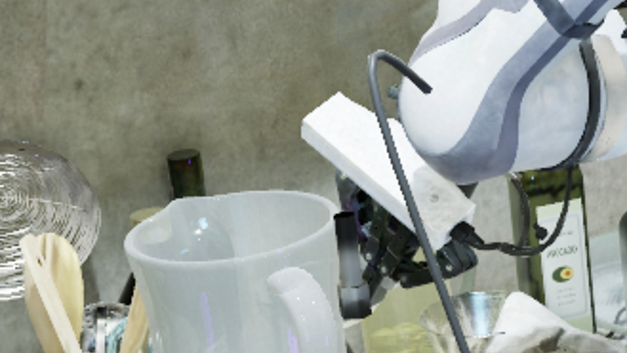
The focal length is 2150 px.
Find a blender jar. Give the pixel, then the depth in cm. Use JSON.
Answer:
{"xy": [225, 334], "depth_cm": 138.9}

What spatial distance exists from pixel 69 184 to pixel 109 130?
11.3 centimetres

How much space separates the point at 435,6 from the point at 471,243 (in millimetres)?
597

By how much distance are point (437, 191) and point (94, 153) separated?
0.449 m

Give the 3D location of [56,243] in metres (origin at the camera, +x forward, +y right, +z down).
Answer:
(1.658, -0.200, 0.052)

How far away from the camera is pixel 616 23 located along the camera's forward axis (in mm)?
1430

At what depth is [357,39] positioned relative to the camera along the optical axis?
1982 mm

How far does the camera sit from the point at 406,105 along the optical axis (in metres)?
1.388

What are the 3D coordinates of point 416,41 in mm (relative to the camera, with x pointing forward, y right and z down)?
(2023, 96, -127)

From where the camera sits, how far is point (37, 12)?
1.782 meters

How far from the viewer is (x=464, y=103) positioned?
4.436 ft

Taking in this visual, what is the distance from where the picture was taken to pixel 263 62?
1925 mm

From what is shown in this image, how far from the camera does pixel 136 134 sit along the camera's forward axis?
6.097 ft

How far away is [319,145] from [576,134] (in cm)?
20.3

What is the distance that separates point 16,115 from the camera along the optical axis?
1786mm
